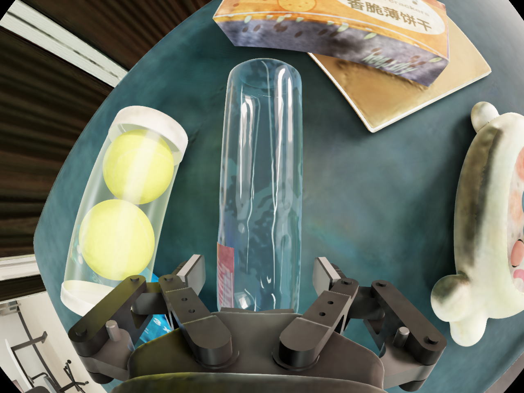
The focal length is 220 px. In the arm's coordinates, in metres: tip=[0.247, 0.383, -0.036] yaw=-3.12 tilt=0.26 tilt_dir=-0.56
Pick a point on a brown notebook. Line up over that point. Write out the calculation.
Brown notebook: pixel (373, 105)
Going straight down, the gripper lands at: (266, 259)
Offset right in the picture ~ 0.091 m
Offset up in the picture ~ 0.129 m
Picture right, in the arm's axes = (cos(yaw), sin(yaw)) = (cos(-3.12), sin(-3.12)) = (-1.000, -0.022)
Picture up, in the arm's axes = (-sin(yaw), cos(yaw)) = (0.022, -1.000)
Move = offset right * picture right + offset up * picture up = 0.091 * (-1.000, -0.022) + 0.129 * (0.022, -1.000) = (-0.088, -0.131) m
Target = tip + move = (0.247, 0.383) + (-0.088, -0.131) = (0.159, 0.252) m
Length of the move = sqrt((-0.088)**2 + (-0.131)**2) = 0.158 m
Lined up already (within 0.02 m)? 0.158 >= 0.02, so no
